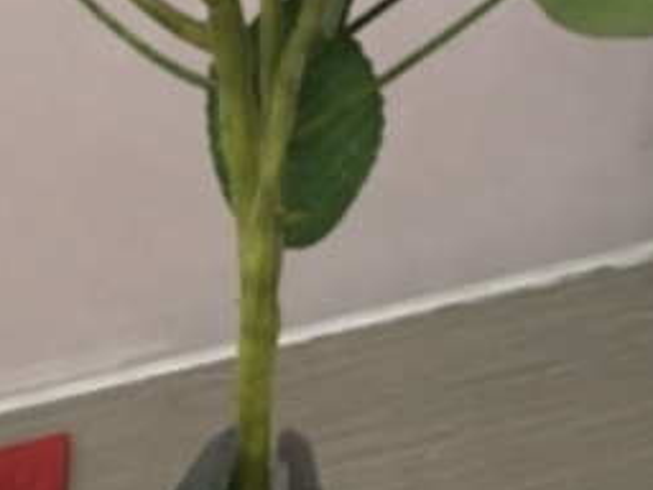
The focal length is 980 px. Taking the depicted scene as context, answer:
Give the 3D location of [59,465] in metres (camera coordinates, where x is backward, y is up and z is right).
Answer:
(-0.519, -0.119, -0.144)

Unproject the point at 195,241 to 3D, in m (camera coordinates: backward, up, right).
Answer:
(-0.560, 0.002, -0.076)

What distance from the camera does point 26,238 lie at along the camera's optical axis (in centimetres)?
54.2

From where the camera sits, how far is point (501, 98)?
0.540 m

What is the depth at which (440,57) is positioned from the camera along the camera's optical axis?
520 mm

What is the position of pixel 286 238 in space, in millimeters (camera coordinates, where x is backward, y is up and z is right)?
(-140, 1, -6)

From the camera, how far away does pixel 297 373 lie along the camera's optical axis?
0.552 m

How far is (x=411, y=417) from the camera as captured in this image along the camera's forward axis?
1.674 ft

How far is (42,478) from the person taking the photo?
0.514 meters

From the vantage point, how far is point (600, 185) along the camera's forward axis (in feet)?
1.914

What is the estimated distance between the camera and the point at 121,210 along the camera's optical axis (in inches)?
21.30

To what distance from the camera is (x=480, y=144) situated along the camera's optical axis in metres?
0.554
